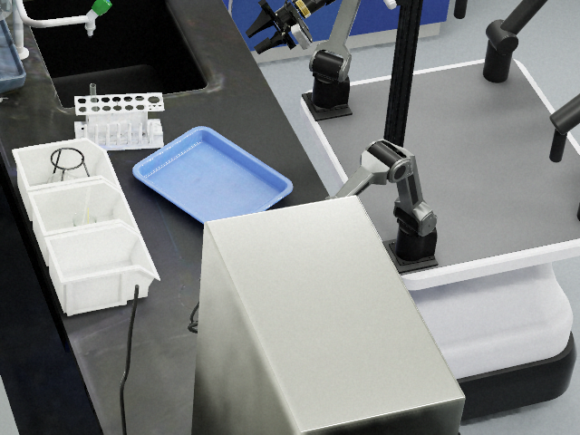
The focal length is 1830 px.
Prompt: Check: the point at column 30, row 229 nearer than 900 centimeters to camera? Reply YES or NO.
Response: YES

Prompt: Tell me how far into the scene the point at column 412, row 373 sits, measured from the camera.
Response: 321 centimeters

Prompt: Depth reading at the white test tube rack at column 120, row 131?
Response: 469 centimeters

Prompt: camera to the empty white bin at column 99, row 265 distance pls
Response: 440 centimeters

Prompt: How far is the point at column 388, row 228 from the blue tray at column 182, row 175?
Response: 55 centimeters

Prompt: How far into the scene is the point at column 145, row 178, counting from the camera?
Response: 459 centimeters

Prompt: Distance of the blue tray at column 182, row 175 from the lens?
Response: 466 centimeters

Prompt: Is the point at column 443, row 253 more distant from the camera than 1000 centimeters? Reply YES or NO.
Response: NO

